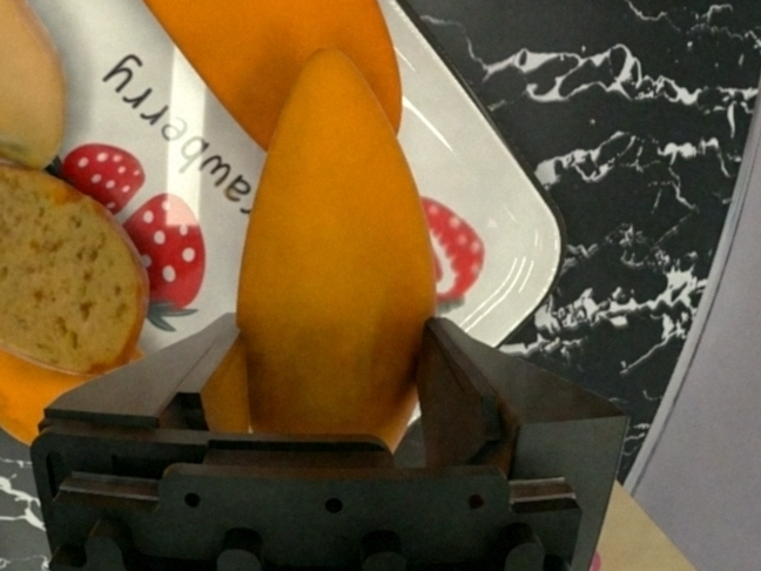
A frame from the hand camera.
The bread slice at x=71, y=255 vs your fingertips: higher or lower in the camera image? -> higher
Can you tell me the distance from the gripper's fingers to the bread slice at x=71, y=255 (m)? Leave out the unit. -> 0.112
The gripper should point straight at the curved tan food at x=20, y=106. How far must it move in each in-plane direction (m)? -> left 0.109, up 0.080
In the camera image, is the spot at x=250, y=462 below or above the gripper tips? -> below
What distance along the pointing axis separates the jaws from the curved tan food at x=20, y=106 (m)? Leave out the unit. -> 0.025
